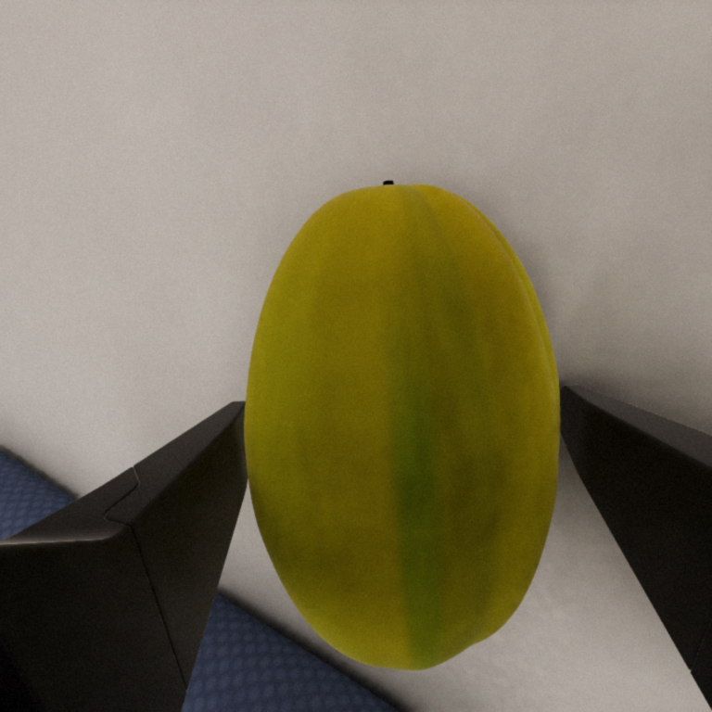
Q: Determine whether the yellow starfruit @ (420, 298) or the surface at (605, 155) is closer to the camera.
A: the yellow starfruit @ (420, 298)
Q: What distance is the surface at (136, 396) from the camera at (centimetres)?
A: 20.0 centimetres
Q: Okay, the surface at (702, 579) versus the surface at (121, 414): which one's closer to the camera?
A: the surface at (702, 579)
Q: Estimate how far from the lens the surface at (700, 443) is. Report lengths in centimetres.
A: 7.7 centimetres
Q: the depth at the surface at (112, 23) (centimetres)?
A: 15.6 centimetres
Q: If I'm looking through this camera, how far away is the surface at (250, 437) (centimetres)?
A: 8.0 centimetres
